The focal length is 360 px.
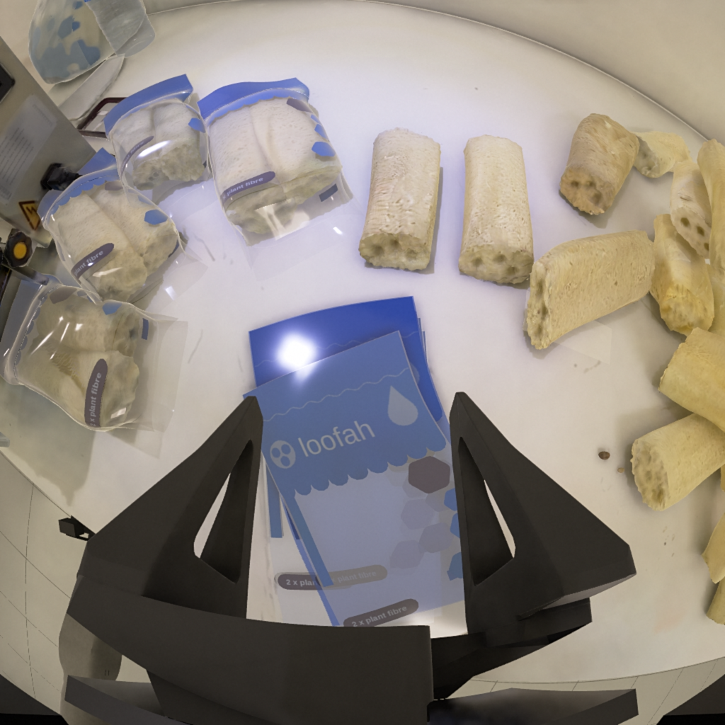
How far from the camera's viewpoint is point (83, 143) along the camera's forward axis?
0.967ft

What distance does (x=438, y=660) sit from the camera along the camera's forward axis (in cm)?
7.2

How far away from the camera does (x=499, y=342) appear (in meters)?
0.291

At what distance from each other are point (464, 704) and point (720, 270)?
335 millimetres

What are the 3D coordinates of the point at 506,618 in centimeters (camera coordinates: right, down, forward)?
(3.4, 6.1, 6.6)

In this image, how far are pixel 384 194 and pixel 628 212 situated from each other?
30.1 cm

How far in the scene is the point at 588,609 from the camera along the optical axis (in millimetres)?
58

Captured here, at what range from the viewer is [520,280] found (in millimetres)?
287

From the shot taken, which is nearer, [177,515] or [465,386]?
[177,515]

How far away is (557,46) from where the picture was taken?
14.84 inches

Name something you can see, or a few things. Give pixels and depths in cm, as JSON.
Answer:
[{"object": "filled clear plastic bag", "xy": [180, 158], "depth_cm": 27.5}, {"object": "pale yellow loofah sponge", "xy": [391, 185], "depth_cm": 27.4}]

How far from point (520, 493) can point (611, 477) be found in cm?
28.8

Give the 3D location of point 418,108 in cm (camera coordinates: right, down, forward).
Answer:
(6.4, -29.4, 34.3)

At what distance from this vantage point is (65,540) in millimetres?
990

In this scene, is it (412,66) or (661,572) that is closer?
(661,572)

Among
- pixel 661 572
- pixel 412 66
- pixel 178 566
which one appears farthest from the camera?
pixel 412 66

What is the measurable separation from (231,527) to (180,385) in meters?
0.220

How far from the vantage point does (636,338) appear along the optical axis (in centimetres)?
29.0
